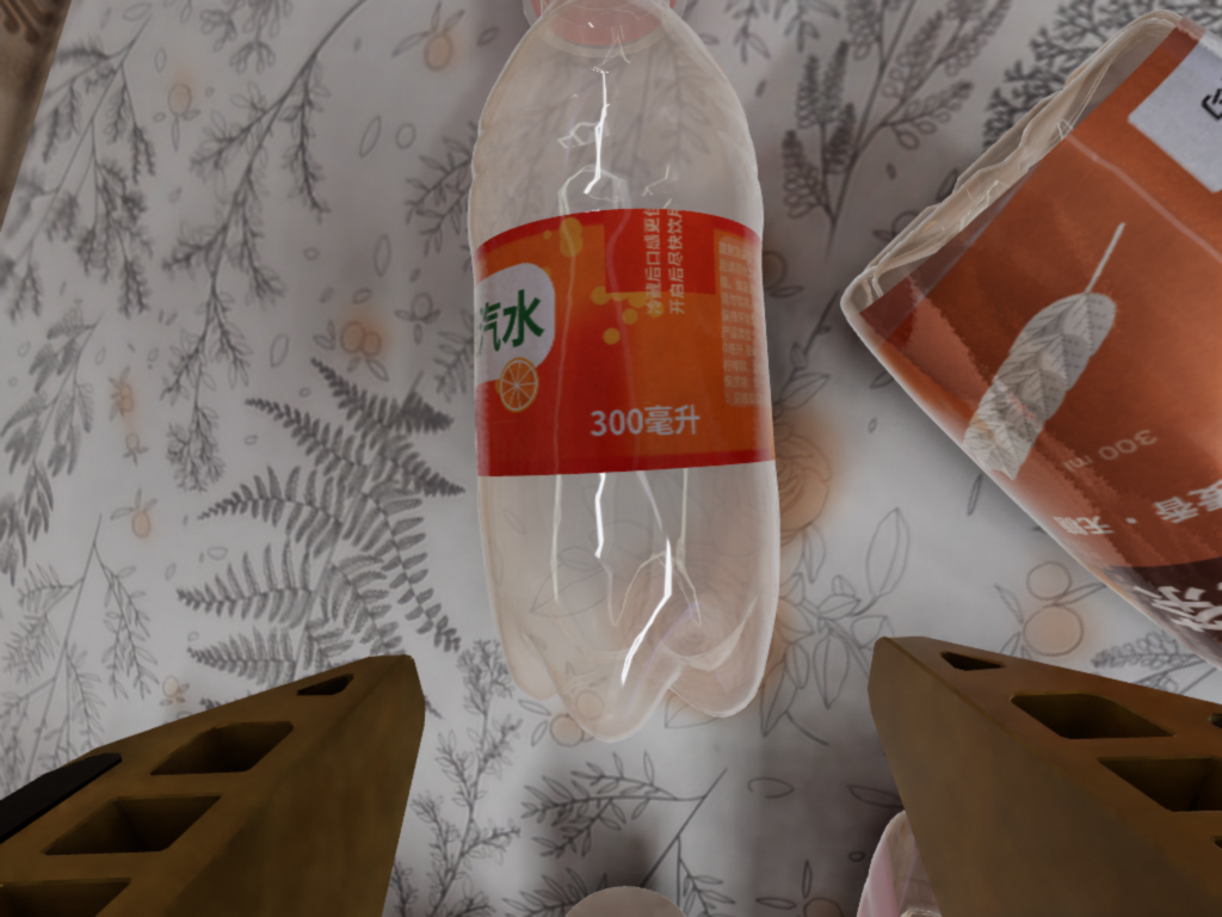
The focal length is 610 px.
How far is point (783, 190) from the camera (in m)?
0.139
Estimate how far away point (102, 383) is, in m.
0.205
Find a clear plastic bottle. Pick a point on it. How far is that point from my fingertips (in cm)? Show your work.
Where the fingertips would meet: pixel (648, 669), depth ≈ 9.4 cm
Clear plastic bottle: pixel (617, 153), depth ≈ 9.5 cm
Ahead = object depth - fingertip depth = 9.5 - 9.4 = 0.1 cm
Right of the fingertips ≈ -0.5 cm
Down from the fingertips ≈ -7.9 cm
Distance = √(ahead² + right² + down²) = √(0.1² + (-0.5)² + (-7.9)²) = 7.9 cm
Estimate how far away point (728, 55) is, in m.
0.140
